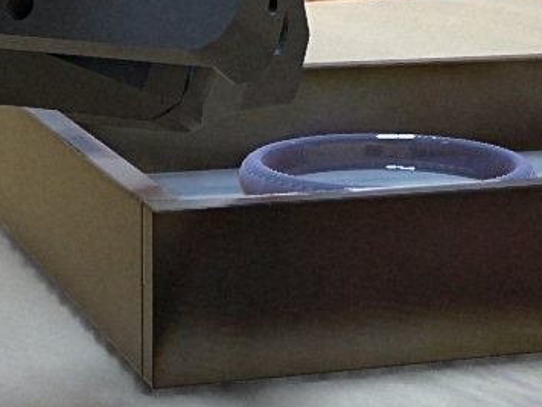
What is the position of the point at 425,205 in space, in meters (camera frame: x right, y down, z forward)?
(0.027, 0.000, 0.352)

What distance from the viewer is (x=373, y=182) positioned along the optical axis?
479 millimetres

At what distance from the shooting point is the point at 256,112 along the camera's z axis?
19.35 inches

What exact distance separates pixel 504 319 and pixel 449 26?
0.468 metres

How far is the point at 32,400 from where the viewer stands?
0.339m

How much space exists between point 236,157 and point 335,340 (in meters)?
0.147

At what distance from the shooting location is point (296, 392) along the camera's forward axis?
13.56 inches

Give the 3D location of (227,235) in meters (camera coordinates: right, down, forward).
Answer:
(-0.007, 0.005, 0.341)

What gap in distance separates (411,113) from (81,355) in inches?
6.54

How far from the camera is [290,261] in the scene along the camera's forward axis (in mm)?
346

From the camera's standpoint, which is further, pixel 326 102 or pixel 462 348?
pixel 326 102

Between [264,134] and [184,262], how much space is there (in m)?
0.157

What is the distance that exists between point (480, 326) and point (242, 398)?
0.159ft

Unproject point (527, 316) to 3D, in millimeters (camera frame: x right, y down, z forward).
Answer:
(47, 21, 363)

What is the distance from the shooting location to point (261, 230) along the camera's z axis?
34.3cm

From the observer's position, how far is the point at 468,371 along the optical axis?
1.172 feet

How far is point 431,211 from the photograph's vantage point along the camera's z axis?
35.3cm

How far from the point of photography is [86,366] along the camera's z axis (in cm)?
35.8

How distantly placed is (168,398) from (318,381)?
28 mm
